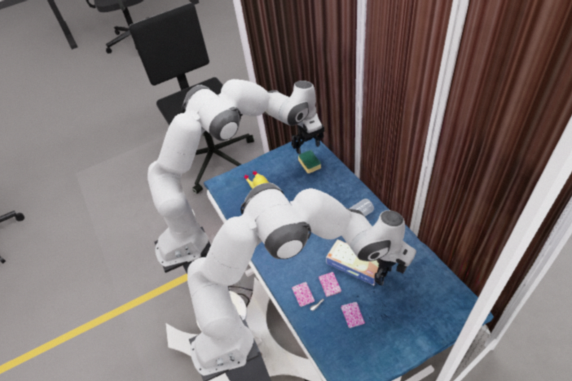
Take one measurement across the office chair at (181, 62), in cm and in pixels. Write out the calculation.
Physical size ≈ 41.5 cm
Edges: (147, 75), (207, 53)
Size in pixels = √((207 − 147)² + (75 − 53)²) = 64 px
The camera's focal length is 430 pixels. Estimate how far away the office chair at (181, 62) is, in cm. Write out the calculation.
Distance = focal length × physical size ÷ size in pixels = 430 × 41.5 ÷ 64 = 278.8 cm
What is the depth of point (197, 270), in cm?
121.4
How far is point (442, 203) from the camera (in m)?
1.781
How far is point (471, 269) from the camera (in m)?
1.906
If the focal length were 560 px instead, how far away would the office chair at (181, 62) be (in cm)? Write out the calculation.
Distance = focal length × physical size ÷ size in pixels = 560 × 41.5 ÷ 64 = 363.1 cm
